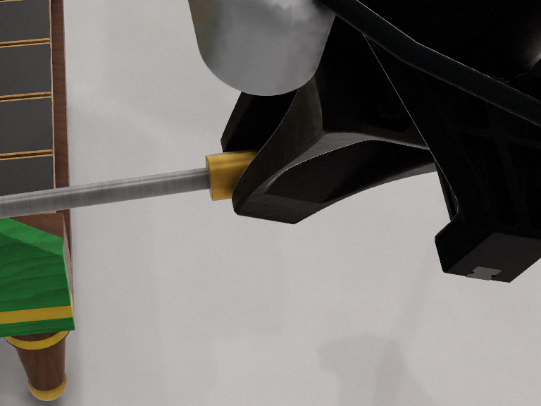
nearest to cam (the point at (20, 19)|the point at (313, 200)) = The point at (313, 200)
extra depth of the point at (28, 80) over the pin at (225, 170) = 11.2 cm
estimated depth of the point at (69, 217) = 54.5 cm
